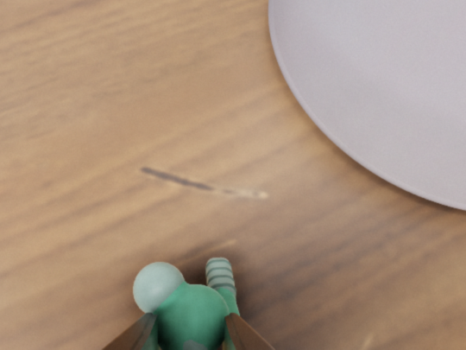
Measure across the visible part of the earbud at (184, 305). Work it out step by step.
Actual size ≈ 2.2 cm
Edges: (141, 309), (236, 302)
Size in pixels = √((236 - 141)² + (309 - 302)²) = 95 px
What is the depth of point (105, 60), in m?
0.162
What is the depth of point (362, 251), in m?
0.140
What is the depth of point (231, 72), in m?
0.164
